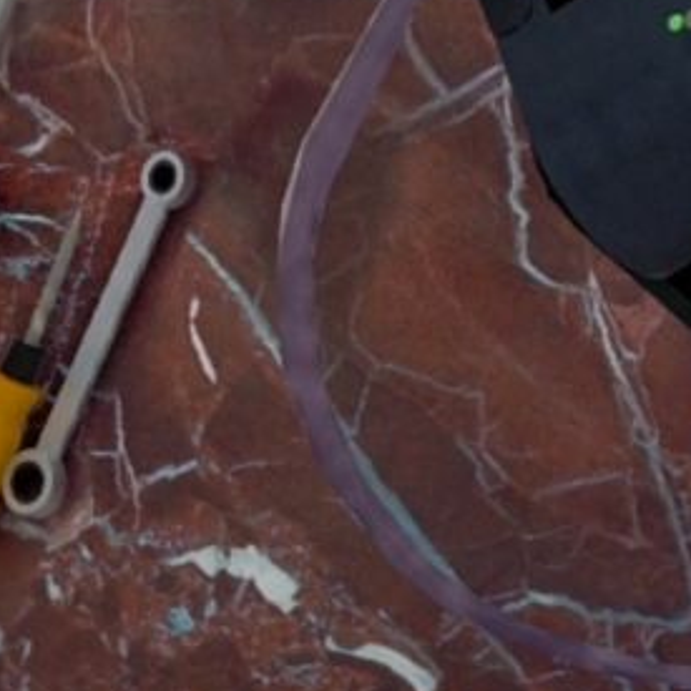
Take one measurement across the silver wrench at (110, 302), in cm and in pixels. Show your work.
Real size ≈ 14.0 cm
Endpoints: (21, 514), (175, 151)
Size in pixels = √((175 - 21)² + (514 - 151)²) = 394 px
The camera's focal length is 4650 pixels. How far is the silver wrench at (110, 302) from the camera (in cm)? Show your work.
Distance from the camera = focal length · real size / size in pixels = 4650 · 14.0 / 394 = 165.2 cm
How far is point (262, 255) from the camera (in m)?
1.615
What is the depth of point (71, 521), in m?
1.649
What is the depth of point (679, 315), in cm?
102.9
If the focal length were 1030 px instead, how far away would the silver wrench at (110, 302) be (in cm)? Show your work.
Distance from the camera = focal length · real size / size in pixels = 1030 · 14.0 / 394 = 36.6 cm
